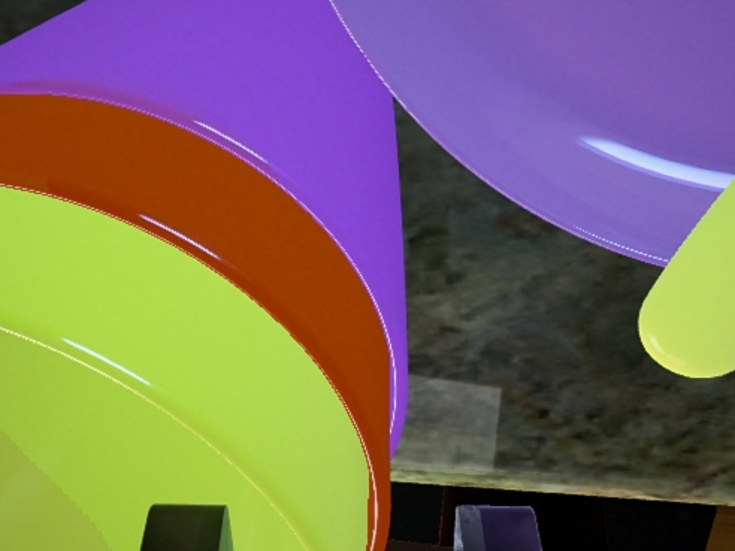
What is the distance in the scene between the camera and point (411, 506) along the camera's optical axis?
2.883 ft

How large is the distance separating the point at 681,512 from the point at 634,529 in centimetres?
4.5

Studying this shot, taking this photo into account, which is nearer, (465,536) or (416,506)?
(465,536)

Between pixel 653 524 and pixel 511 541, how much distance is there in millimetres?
827

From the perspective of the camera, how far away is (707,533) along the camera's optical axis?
0.849 m

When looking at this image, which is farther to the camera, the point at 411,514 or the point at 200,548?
the point at 411,514

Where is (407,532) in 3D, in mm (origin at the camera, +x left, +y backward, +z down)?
(-37, -899, 240)

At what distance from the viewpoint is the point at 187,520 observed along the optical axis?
0.087 metres

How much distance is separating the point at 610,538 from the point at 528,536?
83.6 centimetres

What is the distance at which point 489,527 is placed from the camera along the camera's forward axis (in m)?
0.086

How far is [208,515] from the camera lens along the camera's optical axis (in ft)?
0.286

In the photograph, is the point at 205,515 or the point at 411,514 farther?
the point at 411,514

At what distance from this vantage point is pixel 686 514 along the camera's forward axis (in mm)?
839

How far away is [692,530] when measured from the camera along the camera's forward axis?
0.849 meters

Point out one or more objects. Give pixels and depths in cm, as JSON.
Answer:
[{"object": "red orange cup", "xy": [239, 233], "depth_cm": 9.0}, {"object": "purple cup", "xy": [221, 38], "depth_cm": 12.1}]

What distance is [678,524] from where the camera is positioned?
2.779ft

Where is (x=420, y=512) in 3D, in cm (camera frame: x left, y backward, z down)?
(-4.9, -88.2, 21.8)
